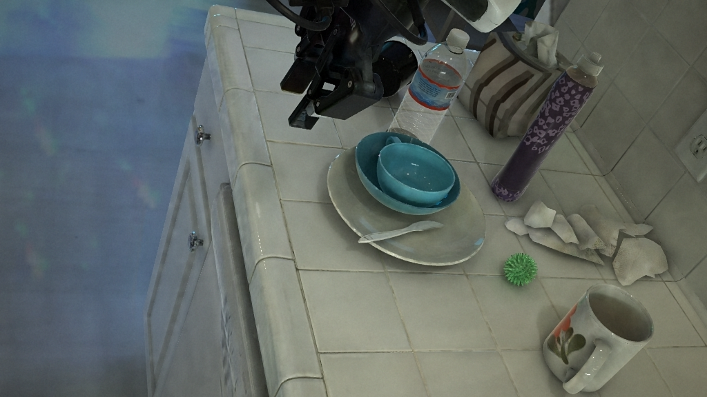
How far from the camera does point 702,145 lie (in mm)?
1032

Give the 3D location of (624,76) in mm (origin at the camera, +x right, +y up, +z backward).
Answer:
(443, 200, -1192)

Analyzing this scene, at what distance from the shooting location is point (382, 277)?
86.2 centimetres

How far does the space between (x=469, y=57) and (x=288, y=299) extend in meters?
0.737

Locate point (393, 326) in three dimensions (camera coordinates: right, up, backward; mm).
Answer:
(44, -143, -812)

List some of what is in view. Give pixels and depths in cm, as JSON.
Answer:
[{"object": "blue cup", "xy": [426, 177], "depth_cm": 97.0}, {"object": "white flower mug", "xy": [596, 358], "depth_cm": 76.4}, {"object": "green ball", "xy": [518, 262], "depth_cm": 91.6}, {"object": "off-white crumpled debris", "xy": [584, 237], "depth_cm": 101.9}, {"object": "clear water bottle", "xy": [443, 60], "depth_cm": 94.2}, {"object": "purple soap bottle", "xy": [548, 131], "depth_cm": 97.5}]

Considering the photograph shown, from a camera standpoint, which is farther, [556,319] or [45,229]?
[45,229]

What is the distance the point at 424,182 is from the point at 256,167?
22.2 centimetres

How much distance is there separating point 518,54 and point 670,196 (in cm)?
31.1

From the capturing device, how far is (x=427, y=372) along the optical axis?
0.781m

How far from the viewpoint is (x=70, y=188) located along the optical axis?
6.625ft

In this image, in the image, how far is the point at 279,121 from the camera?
3.326 ft

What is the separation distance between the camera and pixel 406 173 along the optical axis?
97.3 centimetres

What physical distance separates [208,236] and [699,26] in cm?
79.0

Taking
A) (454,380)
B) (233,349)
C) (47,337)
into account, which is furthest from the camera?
(47,337)

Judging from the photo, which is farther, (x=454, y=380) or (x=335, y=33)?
(x=454, y=380)

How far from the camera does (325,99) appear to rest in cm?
56.6

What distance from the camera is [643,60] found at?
115.6 centimetres
